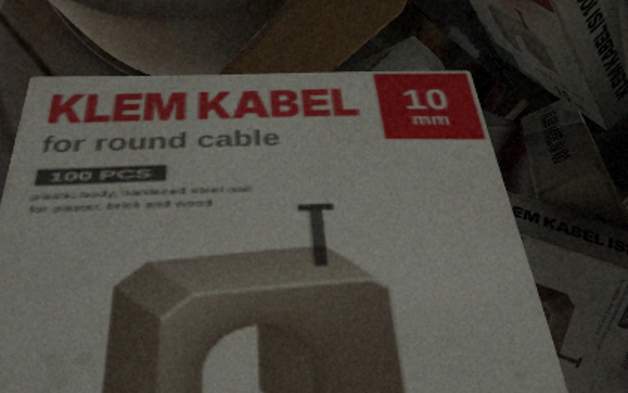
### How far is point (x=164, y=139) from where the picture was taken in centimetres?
I'd say 14.3 centimetres.

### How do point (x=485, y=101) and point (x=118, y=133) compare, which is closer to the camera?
Looks like point (x=118, y=133).

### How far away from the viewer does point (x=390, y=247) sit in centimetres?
Its depth is about 12.7 centimetres.

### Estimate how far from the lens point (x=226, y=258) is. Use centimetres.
Roughly 12.5 centimetres.

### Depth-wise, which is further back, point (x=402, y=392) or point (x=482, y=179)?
I think point (x=482, y=179).

